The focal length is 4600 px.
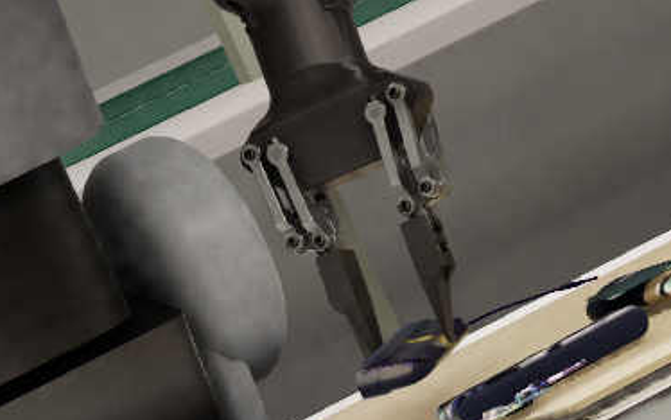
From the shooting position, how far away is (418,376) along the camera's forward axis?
2087mm

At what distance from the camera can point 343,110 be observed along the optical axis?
7.013ft

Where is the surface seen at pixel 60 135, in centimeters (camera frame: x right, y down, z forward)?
(-13.8, -3.7, 231.5)

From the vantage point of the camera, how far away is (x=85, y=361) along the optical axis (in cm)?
234.4

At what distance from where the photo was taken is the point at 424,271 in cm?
212.3

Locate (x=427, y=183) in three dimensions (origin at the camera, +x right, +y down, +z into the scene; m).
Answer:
(0.043, -0.012, 2.119)

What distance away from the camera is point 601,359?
2069 mm

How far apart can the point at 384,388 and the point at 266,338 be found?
311 millimetres

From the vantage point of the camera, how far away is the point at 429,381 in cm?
223.9

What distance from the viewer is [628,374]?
6.367ft

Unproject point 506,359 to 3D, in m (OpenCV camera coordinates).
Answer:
(0.082, 0.072, 2.196)

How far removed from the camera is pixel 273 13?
7.016ft

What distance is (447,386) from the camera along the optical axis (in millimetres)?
2196
